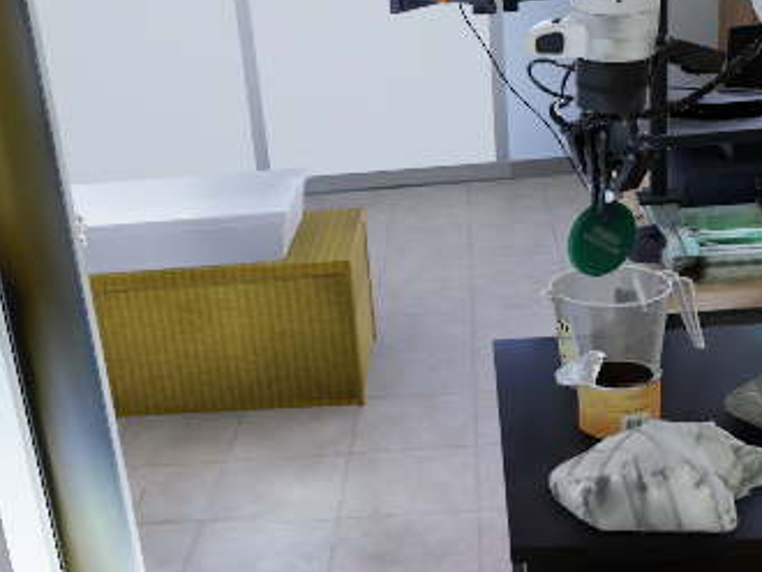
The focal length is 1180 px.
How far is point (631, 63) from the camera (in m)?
1.179
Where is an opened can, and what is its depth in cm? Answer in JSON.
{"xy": [599, 414], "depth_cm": 121.9}
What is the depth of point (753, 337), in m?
1.435
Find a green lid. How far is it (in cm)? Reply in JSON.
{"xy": [594, 259], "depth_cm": 130.9}
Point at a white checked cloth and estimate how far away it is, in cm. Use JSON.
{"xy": [707, 464], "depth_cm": 108.1}
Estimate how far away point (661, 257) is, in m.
1.721
